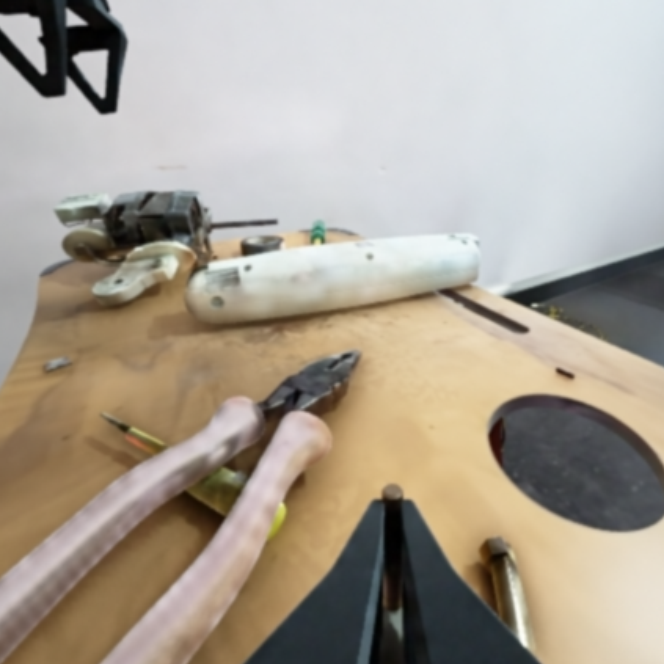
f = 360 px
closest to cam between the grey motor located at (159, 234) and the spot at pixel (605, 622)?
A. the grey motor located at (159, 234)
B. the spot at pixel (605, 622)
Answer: B. the spot at pixel (605, 622)
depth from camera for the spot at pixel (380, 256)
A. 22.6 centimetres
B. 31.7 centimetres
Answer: B. 31.7 centimetres
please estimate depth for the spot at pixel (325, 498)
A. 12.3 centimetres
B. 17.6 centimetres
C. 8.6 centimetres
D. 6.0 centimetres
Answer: B. 17.6 centimetres
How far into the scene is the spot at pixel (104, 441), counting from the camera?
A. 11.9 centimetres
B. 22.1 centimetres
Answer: B. 22.1 centimetres
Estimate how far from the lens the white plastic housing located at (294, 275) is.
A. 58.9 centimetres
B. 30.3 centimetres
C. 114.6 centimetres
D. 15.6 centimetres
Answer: B. 30.3 centimetres
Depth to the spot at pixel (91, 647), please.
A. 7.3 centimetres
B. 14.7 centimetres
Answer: B. 14.7 centimetres
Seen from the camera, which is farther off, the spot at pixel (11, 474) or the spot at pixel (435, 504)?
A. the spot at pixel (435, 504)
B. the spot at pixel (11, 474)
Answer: B. the spot at pixel (11, 474)
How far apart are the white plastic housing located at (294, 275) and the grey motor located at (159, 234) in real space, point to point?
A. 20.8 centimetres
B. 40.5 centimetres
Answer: A. 20.8 centimetres
